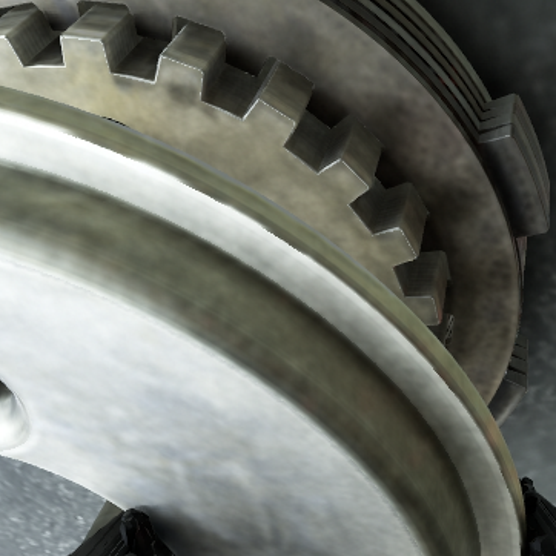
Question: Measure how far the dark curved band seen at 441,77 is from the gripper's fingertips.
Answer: About 5.7 cm from the dark curved band seen at 441,77.

